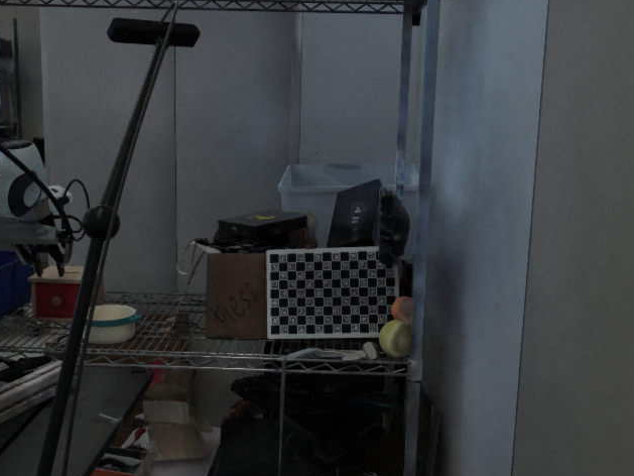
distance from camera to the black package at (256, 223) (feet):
6
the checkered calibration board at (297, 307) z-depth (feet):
6
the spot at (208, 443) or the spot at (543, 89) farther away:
spot at (208, 443)
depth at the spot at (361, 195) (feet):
6
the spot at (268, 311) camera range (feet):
6
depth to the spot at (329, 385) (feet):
6
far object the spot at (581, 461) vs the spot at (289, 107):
spot at (289, 107)
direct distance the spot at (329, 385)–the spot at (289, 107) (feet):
4
